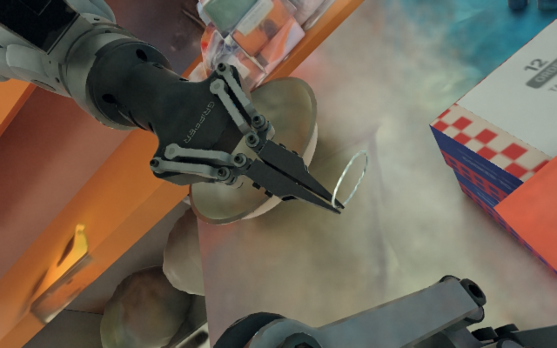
1. Figure out whether point 276,126 or point 487,209 is nearer the camera.
Point 487,209
2. Tell me the distance from the viewpoint to point 197,87. Use centimeters. Round it. Don't use digits.
Nineteen centimetres
3. How far is point 83,254 from me, looking through this camera? Use centimeters. Round it. Don't use digits.
Seventy-eight centimetres
4. Would you say point 296,49 or point 363,284 is farther from the camera?
Point 296,49
